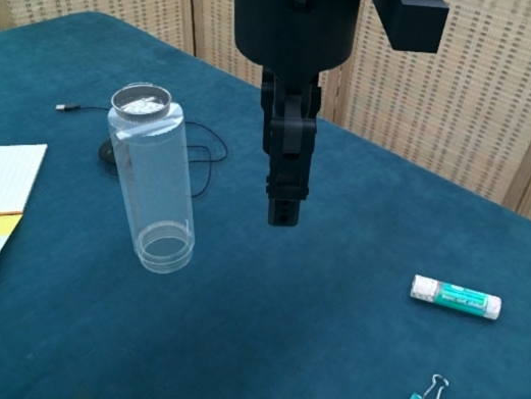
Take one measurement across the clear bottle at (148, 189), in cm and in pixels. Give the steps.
Physical size: about 6.5 cm
Edges: (122, 193), (190, 184)
Size in pixels = sqrt((190 - 122)^2 + (193 - 184)^2) = 69 px
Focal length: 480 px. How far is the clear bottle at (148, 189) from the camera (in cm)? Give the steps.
Depth = focal length * physical size / size in pixels = 480 * 6.5 / 69 = 45.2 cm
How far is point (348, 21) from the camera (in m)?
0.274
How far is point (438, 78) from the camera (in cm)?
100.4
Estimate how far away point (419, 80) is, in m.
1.034
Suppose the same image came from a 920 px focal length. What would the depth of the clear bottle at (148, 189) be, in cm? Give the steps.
Depth = focal length * physical size / size in pixels = 920 * 6.5 / 69 = 86.7 cm
